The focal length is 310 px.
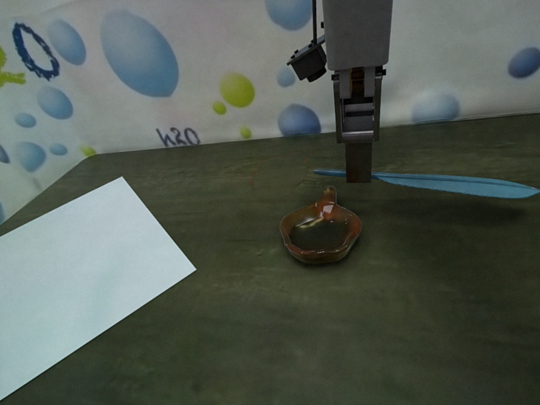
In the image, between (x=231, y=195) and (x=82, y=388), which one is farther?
(x=231, y=195)

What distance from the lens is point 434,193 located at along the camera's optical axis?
0.334 m

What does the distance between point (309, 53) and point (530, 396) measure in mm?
267

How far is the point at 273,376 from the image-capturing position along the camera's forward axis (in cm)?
22.2

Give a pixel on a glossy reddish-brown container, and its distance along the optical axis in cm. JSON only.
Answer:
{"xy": [305, 225], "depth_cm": 31.8}

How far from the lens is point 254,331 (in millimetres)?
252

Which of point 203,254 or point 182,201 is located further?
point 182,201

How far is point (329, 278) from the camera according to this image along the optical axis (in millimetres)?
277

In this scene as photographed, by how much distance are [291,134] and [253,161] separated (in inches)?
3.58

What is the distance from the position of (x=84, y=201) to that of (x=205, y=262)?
28.5 cm

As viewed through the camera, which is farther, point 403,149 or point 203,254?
point 403,149

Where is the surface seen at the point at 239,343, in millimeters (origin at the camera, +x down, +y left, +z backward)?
(112, 24, -247)

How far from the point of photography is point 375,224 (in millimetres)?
317

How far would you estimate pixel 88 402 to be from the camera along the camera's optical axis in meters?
0.236

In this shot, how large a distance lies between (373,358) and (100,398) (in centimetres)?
20.5

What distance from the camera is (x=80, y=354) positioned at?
0.270 meters

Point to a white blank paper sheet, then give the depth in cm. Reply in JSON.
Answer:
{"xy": [86, 244], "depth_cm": 39.6}

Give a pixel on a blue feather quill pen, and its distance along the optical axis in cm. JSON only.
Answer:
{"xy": [473, 189], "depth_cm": 27.5}

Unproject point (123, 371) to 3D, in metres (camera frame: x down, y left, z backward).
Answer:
(0.135, 0.117, -0.249)

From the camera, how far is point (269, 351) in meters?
0.237
